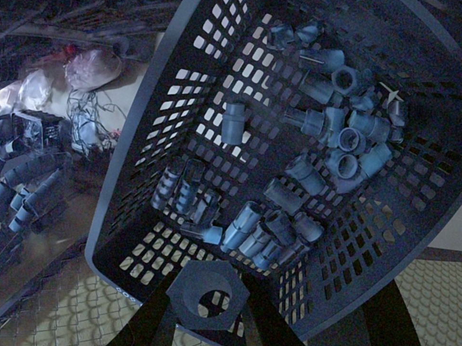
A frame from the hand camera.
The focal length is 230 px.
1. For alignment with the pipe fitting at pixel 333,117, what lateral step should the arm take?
right: 15.7 centimeters
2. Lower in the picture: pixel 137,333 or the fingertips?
pixel 137,333
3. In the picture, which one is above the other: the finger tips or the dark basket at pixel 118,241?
the dark basket at pixel 118,241
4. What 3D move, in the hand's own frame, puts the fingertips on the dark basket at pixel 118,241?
left: 15.0 centimeters, down: 14.8 centimeters and forward: 18.3 centimeters
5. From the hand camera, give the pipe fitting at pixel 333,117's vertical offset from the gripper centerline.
up: 4.1 centimeters
